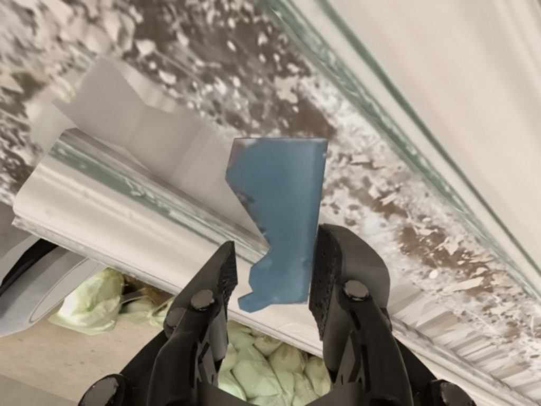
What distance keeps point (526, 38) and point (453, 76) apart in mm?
48

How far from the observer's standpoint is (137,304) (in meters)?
1.355

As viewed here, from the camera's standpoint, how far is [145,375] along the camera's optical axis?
0.061 m

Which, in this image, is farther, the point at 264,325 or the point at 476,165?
the point at 264,325

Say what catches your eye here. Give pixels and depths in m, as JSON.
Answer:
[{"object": "blue flat scraper", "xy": [280, 198], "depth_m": 0.106}]

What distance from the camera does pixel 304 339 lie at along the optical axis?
273 millimetres

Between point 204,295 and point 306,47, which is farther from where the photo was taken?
point 306,47

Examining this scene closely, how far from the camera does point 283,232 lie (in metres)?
0.116

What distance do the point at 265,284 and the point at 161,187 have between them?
124 mm

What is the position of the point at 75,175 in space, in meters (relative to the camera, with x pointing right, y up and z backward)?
(-0.162, 0.023, -0.167)

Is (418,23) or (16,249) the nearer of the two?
(418,23)

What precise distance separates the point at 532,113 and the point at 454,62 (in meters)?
0.074

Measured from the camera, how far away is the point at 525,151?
14.7cm

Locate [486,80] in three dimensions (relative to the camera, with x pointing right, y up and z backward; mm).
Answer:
(136, 77, -126)

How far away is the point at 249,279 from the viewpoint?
13.4cm

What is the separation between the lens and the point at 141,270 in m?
0.222

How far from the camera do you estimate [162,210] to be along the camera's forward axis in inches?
7.30

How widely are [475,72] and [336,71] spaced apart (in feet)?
0.272
